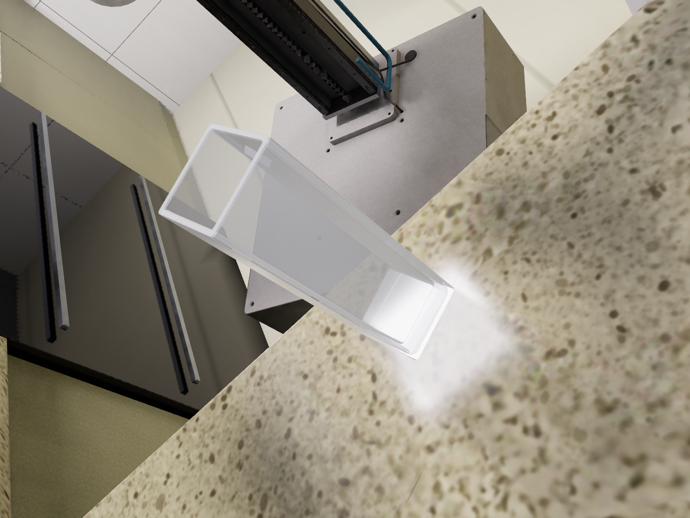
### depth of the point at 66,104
209.4 cm

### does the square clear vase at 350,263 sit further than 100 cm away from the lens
No

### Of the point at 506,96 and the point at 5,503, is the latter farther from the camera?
No

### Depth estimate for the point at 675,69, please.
56.6 cm

